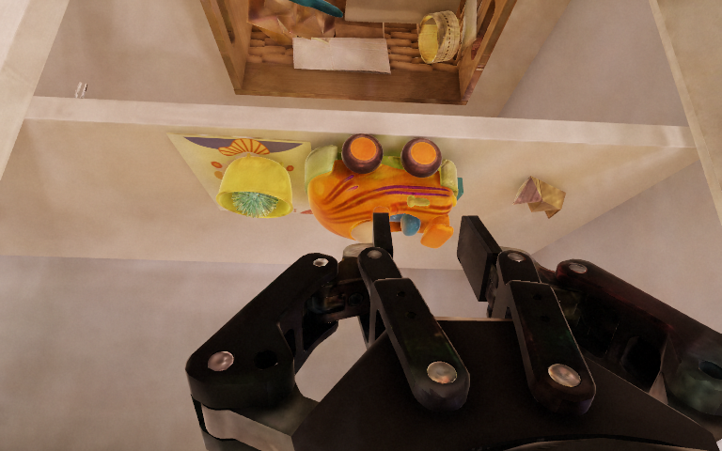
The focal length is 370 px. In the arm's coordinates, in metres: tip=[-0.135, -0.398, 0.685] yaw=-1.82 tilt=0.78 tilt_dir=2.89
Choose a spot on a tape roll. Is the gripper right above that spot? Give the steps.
Tape roll: at (448, 41)
Going straight down, the gripper lands: above the image
Offset right in the image ≈ 0.068 m
Offset up in the image ≈ -0.162 m
Image right, in the arm's axes = (cos(yaw), sin(yaw)) = (cos(-1.82), sin(-1.82)) = (-0.247, -0.969)
Image up, in the arm's axes = (-sin(yaw), cos(yaw)) = (0.969, -0.247)
Move = offset right * image right + offset up * image up = 0.068 * (-0.247, -0.969) + (-0.162) * (0.969, -0.247) = (-0.174, -0.026) m
Target = tip + move = (-0.135, -0.398) + (-0.174, -0.026) = (-0.309, -0.424) m
Length of the move = sqrt((-0.174)^2 + (-0.026)^2) = 0.176 m
Lined up (within 0.02 m)? 0.176 >= 0.02, so no
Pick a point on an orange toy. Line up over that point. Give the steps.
Orange toy: at (384, 187)
Going straight down, the gripper lands: above the image
Offset right in the image ≈ -0.013 m
Offset up in the image ≈ -0.075 m
Image right, in the arm's axes = (cos(yaw), sin(yaw)) = (cos(-1.82), sin(-1.82)) = (-0.247, -0.969)
Image up, in the arm's axes = (-sin(yaw), cos(yaw)) = (0.969, -0.247)
Move = offset right * image right + offset up * image up = -0.013 * (-0.247, -0.969) + (-0.075) * (0.969, -0.247) = (-0.069, 0.031) m
Target = tip + move = (-0.135, -0.398) + (-0.069, 0.031) = (-0.204, -0.367) m
Length of the move = sqrt((-0.069)^2 + 0.031^2) = 0.076 m
Lined up already (within 0.02 m)? 0.076 >= 0.02, so no
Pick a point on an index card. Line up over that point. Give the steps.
Index card: at (313, 57)
Going straight down, the gripper lands: above the image
Offset right in the image ≈ -0.093 m
Offset up in the image ≈ -0.206 m
Image right, in the arm's axes = (cos(yaw), sin(yaw)) = (cos(-1.82), sin(-1.82)) = (-0.247, -0.969)
Image up, in the arm's axes = (-sin(yaw), cos(yaw)) = (0.969, -0.247)
Move = offset right * image right + offset up * image up = -0.093 * (-0.247, -0.969) + (-0.206) * (0.969, -0.247) = (-0.177, 0.141) m
Target = tip + move = (-0.135, -0.398) + (-0.177, 0.141) = (-0.312, -0.257) m
Length of the move = sqrt((-0.177)^2 + 0.141^2) = 0.226 m
Lined up already (within 0.02 m)? 0.226 >= 0.02, so no
